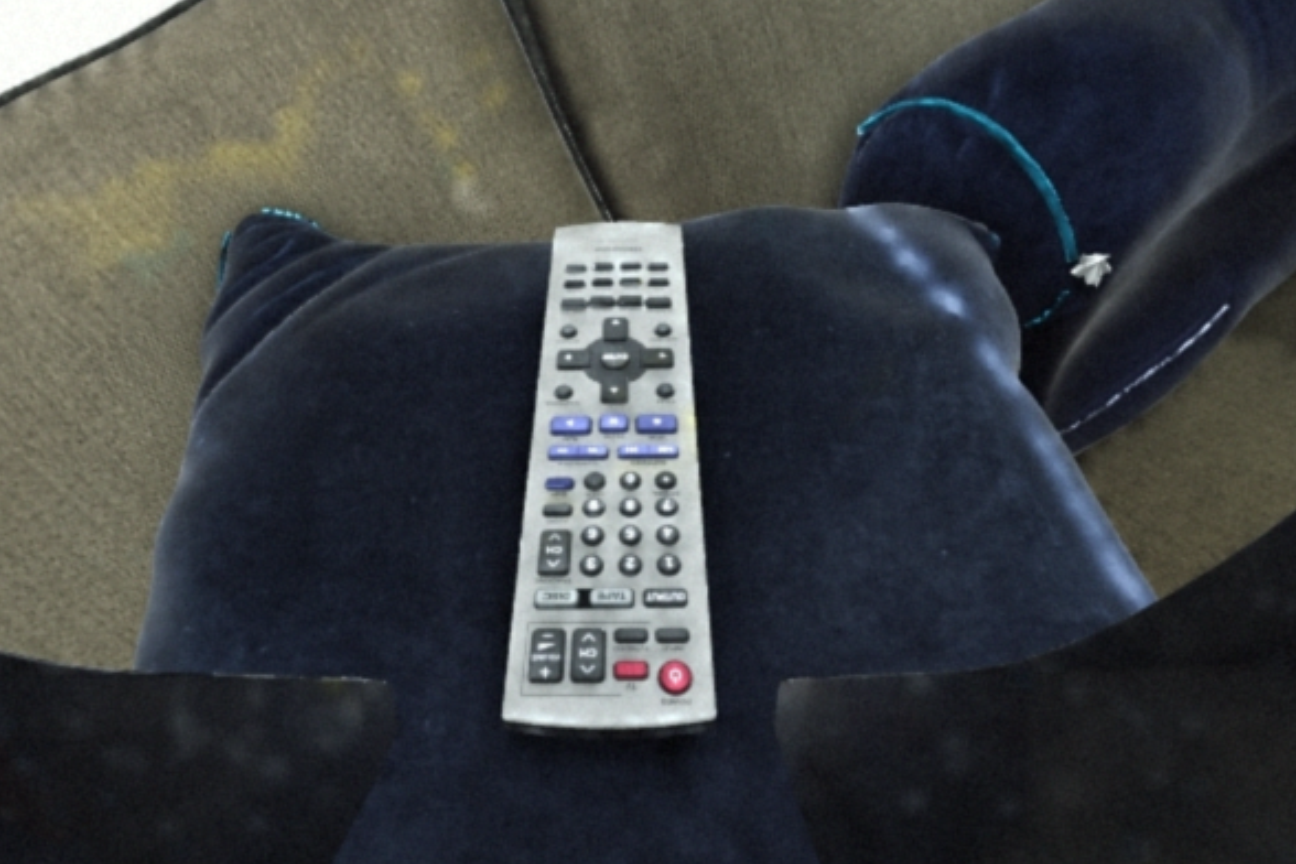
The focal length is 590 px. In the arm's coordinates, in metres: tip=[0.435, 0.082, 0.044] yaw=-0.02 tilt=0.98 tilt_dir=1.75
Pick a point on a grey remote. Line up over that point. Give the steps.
Grey remote: pixel (613, 655)
Where the gripper would land: (620, 722)
Offset right in the image: about -0.001 m
Offset up in the image: about 0.015 m
Image right, in the arm's axes = (cos(yaw), sin(yaw)) = (cos(-0.02), sin(-0.02)) = (1.000, -0.020)
Image up, in the arm's axes = (-sin(yaw), cos(yaw)) = (0.020, 1.000)
Move = offset right * image right + offset up * image up = -0.001 * (1.000, -0.020) + 0.015 * (0.020, 1.000) = (-0.001, 0.015) m
Goal = tip + move = (0.435, 0.082) + (-0.001, 0.015) = (0.434, 0.097) m
Length of the move = sqrt((-0.001)^2 + 0.015^2) = 0.015 m
Lined up already (within 0.02 m)? 0.015 < 0.02, so yes
